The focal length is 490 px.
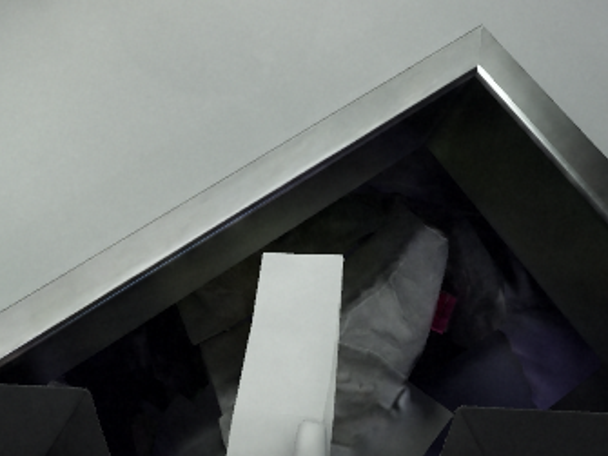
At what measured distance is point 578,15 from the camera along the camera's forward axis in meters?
0.24

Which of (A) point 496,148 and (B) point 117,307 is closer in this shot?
(B) point 117,307

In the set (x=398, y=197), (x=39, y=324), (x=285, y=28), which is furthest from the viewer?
(x=398, y=197)

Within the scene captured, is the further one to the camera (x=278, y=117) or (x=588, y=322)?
(x=588, y=322)

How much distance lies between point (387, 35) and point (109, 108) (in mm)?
132

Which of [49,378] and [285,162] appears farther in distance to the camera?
[49,378]

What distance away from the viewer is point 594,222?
8.79 inches

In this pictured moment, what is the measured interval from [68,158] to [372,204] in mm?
256

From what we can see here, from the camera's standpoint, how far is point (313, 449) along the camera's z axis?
0.471ft

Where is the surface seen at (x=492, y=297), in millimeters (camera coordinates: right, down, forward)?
(144, 53, 395)

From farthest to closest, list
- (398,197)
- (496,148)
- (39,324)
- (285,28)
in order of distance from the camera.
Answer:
(398,197) > (496,148) > (285,28) > (39,324)

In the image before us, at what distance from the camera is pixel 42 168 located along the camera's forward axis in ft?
0.65

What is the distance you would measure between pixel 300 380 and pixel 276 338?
0.057 feet

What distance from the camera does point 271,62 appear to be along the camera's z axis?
222 millimetres

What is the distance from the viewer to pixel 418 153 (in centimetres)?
45.9

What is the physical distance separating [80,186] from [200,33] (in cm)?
9.0

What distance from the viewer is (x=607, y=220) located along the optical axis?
0.21 m

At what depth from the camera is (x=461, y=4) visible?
0.785 ft

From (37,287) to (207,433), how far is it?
0.32 meters

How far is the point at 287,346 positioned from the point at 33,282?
0.10m

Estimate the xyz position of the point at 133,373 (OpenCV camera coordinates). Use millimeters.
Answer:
(-168, 142, 470)

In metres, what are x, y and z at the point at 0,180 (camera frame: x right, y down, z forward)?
(-0.129, -0.020, 0.196)

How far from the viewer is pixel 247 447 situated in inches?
5.99
